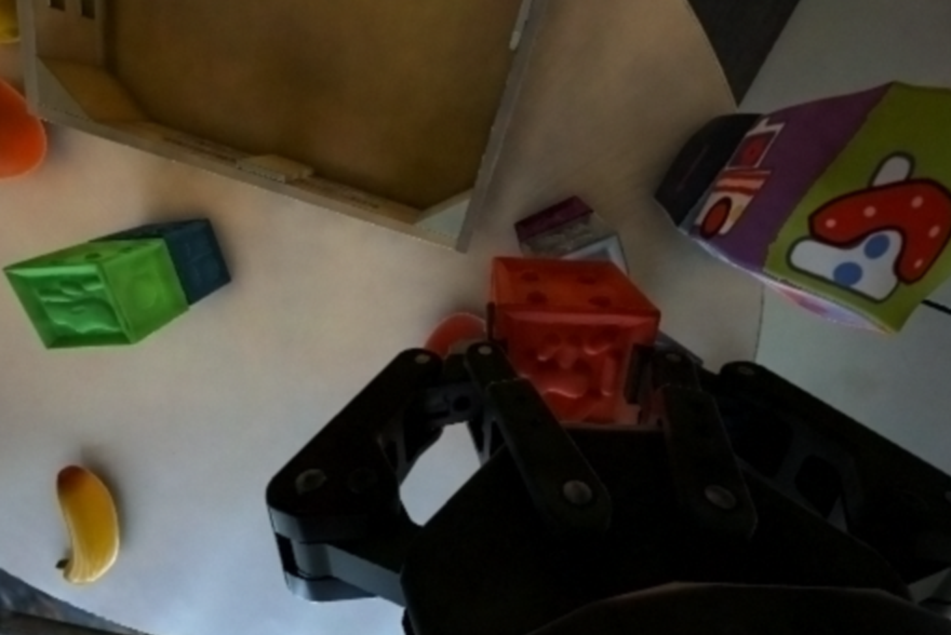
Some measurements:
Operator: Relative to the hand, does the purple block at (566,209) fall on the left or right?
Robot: My answer: right.
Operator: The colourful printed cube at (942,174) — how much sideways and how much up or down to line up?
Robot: 5.9in right and 2.3in up.
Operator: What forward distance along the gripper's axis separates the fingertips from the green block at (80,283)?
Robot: Roughly 2.7in ahead of the tips.
